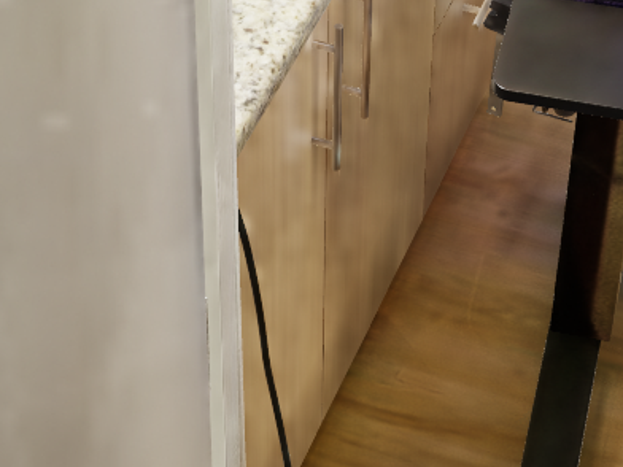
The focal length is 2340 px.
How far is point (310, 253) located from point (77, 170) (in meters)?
1.039

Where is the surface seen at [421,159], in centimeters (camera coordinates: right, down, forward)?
(14.6, -9.8, 309.5)

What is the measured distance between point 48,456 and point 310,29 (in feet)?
2.104

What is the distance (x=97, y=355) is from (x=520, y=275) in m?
1.484

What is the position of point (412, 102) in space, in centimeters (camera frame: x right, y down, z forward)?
(12.7, -16.5, 295.1)

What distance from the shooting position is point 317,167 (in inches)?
101.98

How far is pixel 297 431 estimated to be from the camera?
2.843m

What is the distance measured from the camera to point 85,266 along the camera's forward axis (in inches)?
67.42

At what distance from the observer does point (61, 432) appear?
5.946ft

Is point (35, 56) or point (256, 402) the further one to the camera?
point (256, 402)

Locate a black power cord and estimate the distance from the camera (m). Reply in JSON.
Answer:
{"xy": [253, 280], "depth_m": 2.204}

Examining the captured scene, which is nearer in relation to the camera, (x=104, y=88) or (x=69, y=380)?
(x=104, y=88)

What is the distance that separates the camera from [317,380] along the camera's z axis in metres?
2.866

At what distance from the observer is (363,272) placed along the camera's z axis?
2.946m

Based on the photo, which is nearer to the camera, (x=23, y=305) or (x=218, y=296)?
(x=23, y=305)

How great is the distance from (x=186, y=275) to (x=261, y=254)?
0.660m

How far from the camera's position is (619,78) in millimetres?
2395

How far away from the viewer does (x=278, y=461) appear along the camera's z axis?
9.162ft
